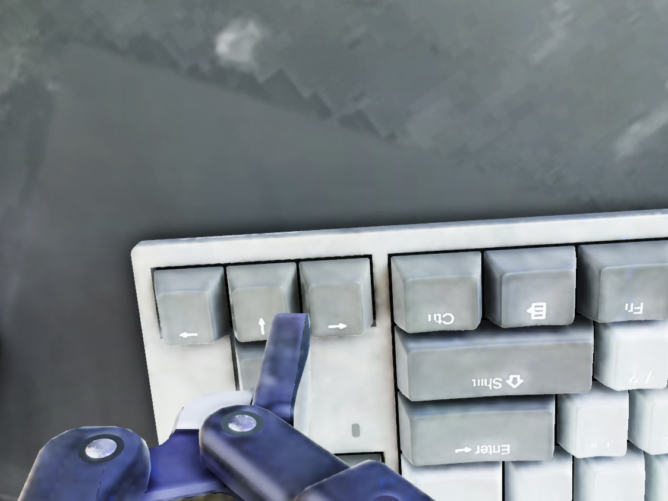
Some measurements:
How far does the camera sit from pixel x=125, y=454? Answer: 10.5 cm
From where this photo was taken, how far away is pixel x=608, y=469? Answer: 21.3 cm
When you look at this photo, can you tell me which of the two, pixel x=345, y=68 or pixel x=18, y=379, is positioned farther away from the camera that took it? Answer: Pixel x=18, y=379
